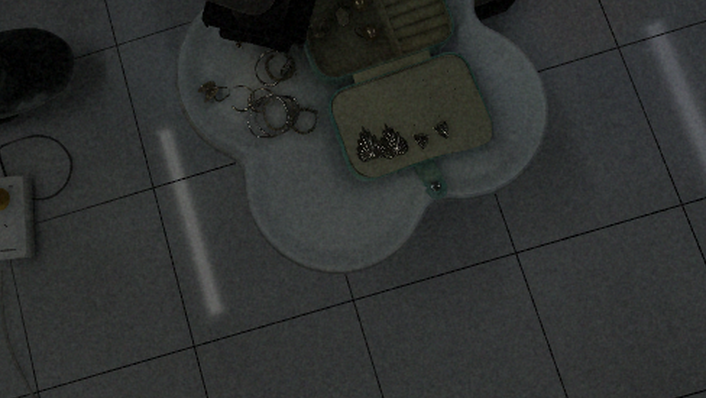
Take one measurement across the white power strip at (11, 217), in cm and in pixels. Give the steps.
Physical size ≈ 15.3 cm
Edge pixels: (10, 176), (13, 258)
Size in the image = √((13 − 10)² + (258 − 176)²) = 82 px
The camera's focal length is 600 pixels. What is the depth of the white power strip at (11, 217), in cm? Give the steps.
Depth = focal length × physical size / size in the image = 600 × 15.3 / 82 = 112.0 cm
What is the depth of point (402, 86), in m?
0.644
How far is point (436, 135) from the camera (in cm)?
63.1
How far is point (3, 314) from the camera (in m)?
1.124
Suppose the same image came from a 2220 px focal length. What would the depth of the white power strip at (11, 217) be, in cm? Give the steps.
Depth = focal length × physical size / size in the image = 2220 × 15.3 / 82 = 414.2 cm
